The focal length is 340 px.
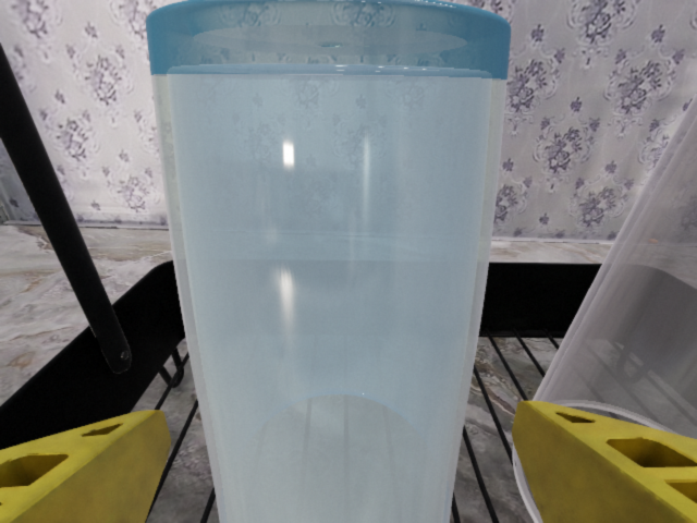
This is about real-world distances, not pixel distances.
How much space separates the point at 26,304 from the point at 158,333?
18.6cm

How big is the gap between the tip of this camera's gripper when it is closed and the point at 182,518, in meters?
0.106

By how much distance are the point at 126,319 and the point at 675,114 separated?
531 mm

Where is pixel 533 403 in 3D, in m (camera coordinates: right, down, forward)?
(0.045, 0.035, 0.084)

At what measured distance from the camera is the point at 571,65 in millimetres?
353

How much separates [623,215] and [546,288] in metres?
0.319

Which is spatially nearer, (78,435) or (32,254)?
(78,435)

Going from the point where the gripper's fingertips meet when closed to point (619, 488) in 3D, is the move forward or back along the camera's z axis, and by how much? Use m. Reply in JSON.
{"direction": "back", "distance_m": 0.034}

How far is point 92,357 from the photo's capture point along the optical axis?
0.443 feet

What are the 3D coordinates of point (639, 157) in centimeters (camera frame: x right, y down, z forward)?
(33.0, -11.8, 38.8)

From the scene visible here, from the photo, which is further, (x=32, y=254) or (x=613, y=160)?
(x=613, y=160)

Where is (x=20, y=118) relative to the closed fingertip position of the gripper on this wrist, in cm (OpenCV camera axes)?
(-9.3, -8.3, 0.9)

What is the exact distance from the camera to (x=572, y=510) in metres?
0.068

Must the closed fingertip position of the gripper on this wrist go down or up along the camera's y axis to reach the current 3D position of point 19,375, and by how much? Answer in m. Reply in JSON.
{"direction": "down", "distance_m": 0.028}

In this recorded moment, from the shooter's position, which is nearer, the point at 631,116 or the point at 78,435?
the point at 78,435

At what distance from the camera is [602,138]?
1.253 feet

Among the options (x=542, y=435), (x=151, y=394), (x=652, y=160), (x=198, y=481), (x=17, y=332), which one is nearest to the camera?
(x=542, y=435)

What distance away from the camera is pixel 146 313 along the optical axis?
17.0 centimetres

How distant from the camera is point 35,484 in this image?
0.055m

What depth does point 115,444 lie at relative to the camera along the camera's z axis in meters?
0.069

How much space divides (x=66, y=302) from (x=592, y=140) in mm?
540

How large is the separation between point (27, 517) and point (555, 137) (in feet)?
1.541

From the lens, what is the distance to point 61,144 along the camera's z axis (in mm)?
420

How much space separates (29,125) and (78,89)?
0.390 m

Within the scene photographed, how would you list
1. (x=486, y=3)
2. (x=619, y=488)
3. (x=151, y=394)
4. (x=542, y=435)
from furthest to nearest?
1. (x=486, y=3)
2. (x=151, y=394)
3. (x=542, y=435)
4. (x=619, y=488)

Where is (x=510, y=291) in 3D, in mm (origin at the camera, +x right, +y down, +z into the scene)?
(94, 17, 200)

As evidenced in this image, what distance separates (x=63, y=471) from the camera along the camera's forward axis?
0.192 feet
